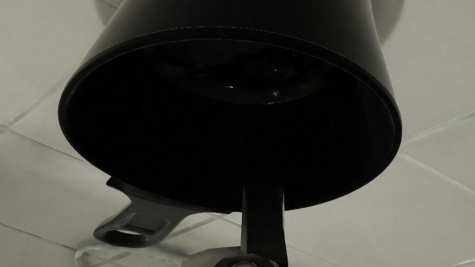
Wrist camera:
Q1. With 2 inches more along my pointing direction, would I still be short of the black container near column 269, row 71?
A1. Yep

Q2. Test item: indicate whether the black container is located left or right of the gripper. Reply in plain English.
A2. My answer: left.

